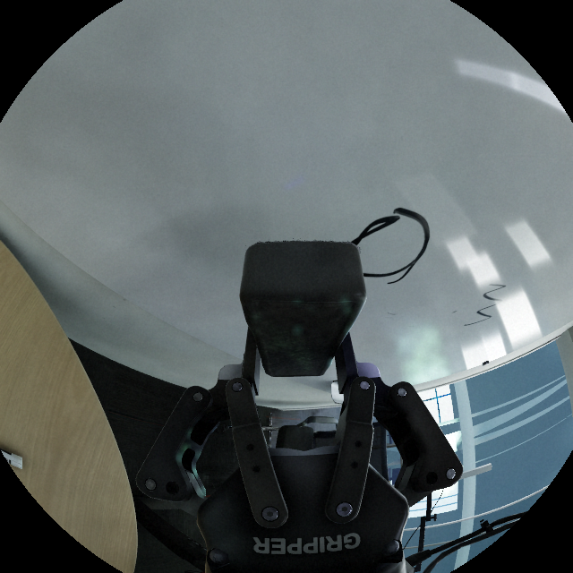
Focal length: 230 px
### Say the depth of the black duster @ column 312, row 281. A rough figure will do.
Approximately 8 centimetres.

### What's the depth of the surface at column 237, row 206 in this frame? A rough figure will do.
Approximately 14 centimetres.

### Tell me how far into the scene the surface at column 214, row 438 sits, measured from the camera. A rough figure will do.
Approximately 111 centimetres.

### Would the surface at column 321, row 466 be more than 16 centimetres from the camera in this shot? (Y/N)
N.

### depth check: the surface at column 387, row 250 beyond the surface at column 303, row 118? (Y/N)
Y.

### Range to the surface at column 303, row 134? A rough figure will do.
Approximately 10 centimetres.

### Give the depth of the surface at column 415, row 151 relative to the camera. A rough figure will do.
Approximately 10 centimetres.

